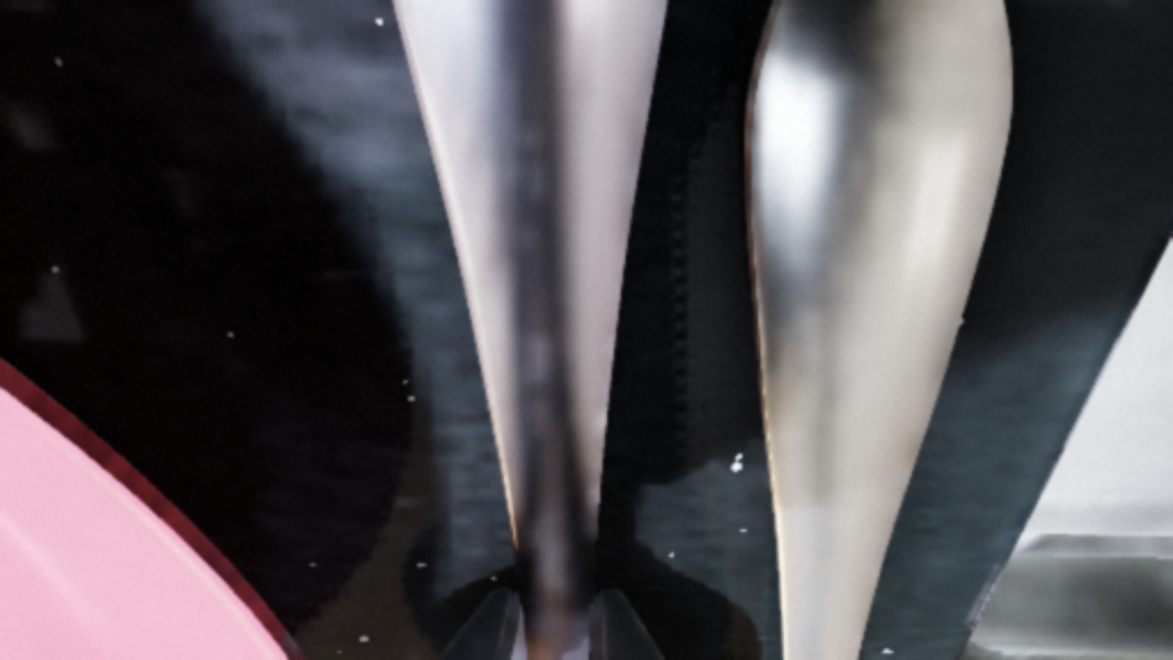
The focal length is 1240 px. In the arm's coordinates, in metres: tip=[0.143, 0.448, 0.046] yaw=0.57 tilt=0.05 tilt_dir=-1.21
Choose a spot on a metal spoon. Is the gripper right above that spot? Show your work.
Metal spoon: at (862, 241)
Spot straight below the gripper: (557, 481)
Error right in the picture ~ 0.023 m
Error up in the picture ~ 0.039 m
Picture right, in the arm's axes = (cos(yaw), sin(yaw)) = (cos(0.57), sin(0.57)) = (0.842, 0.540)
Picture up, in the arm's axes = (-sin(yaw), cos(yaw)) = (-0.540, 0.842)
Move = error right * picture right + error up * picture up = 0.023 * (0.842, 0.540) + 0.039 * (-0.540, 0.842) = (-0.002, 0.045) m
Goal = tip + move = (0.143, 0.448) + (-0.002, 0.045) = (0.141, 0.493) m
Length of the move = sqrt((-0.002)**2 + 0.045**2) = 0.045 m
Lined up (within 0.02 m)? 0.045 >= 0.02, so no
